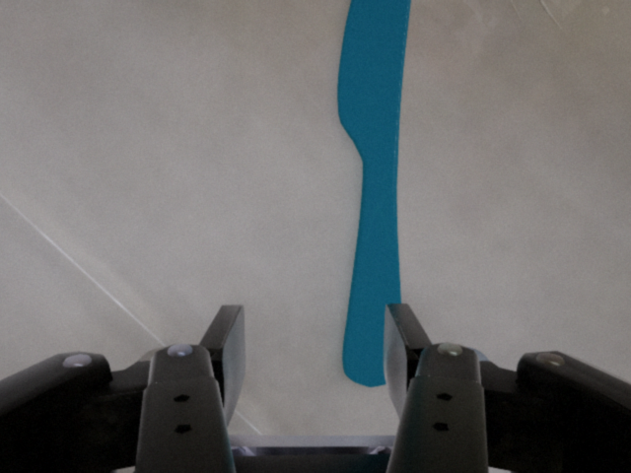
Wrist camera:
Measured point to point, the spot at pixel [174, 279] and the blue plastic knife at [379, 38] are 121 mm apart.
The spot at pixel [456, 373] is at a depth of 97 mm.
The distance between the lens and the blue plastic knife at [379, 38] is 183 mm.
